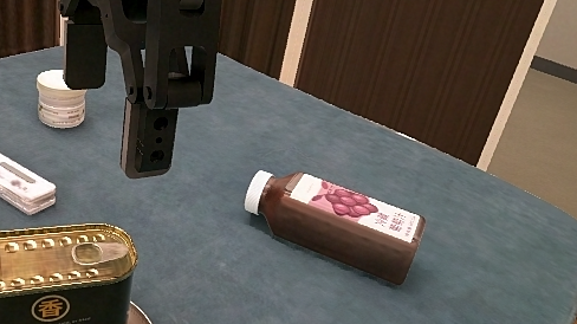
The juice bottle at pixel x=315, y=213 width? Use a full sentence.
The real width of the juice bottle at pixel x=315, y=213 is roughly 6.4 cm.
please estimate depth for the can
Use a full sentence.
The distance from the camera to the can is 34.4 cm.
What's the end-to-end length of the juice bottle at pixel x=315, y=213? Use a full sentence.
Measured end to end, the juice bottle at pixel x=315, y=213 is approximately 14.3 cm.
